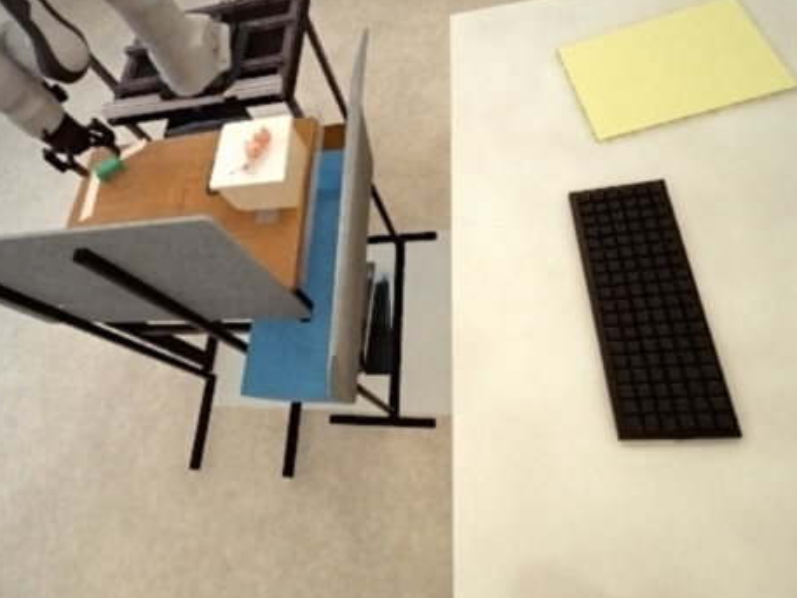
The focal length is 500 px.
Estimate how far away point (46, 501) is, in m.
1.619
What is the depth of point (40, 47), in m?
0.832
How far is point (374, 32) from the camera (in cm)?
207.5
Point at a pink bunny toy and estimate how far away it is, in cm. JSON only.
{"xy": [258, 142], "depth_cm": 88.9}
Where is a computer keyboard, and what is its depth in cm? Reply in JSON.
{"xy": [637, 250], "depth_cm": 68.3}
